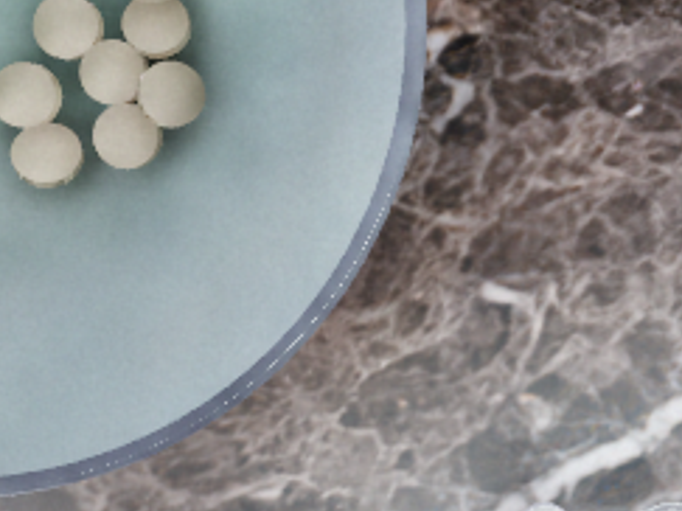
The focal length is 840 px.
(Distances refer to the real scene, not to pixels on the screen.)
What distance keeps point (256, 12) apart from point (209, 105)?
0.020m

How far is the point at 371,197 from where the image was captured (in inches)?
4.23

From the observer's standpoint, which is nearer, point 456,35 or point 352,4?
point 352,4

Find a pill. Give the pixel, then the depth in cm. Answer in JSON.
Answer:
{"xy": [54, 29], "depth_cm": 15.6}

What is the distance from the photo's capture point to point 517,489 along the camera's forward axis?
17.6 centimetres

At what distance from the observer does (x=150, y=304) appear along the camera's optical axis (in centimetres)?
14.4

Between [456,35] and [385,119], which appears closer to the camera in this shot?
[385,119]

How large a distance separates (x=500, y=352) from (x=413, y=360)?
1.8cm

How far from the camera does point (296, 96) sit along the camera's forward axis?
0.469 ft

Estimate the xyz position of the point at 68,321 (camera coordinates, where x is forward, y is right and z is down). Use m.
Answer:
(0.145, -0.044, 0.010)

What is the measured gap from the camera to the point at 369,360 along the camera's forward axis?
17.5 centimetres

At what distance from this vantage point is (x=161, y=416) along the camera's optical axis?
0.380 ft

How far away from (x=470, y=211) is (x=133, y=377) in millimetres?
74

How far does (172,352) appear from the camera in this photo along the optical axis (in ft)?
0.427

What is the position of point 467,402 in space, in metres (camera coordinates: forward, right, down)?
(0.174, 0.026, 0.030)

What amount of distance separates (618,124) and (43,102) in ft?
0.363

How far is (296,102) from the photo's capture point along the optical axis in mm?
143
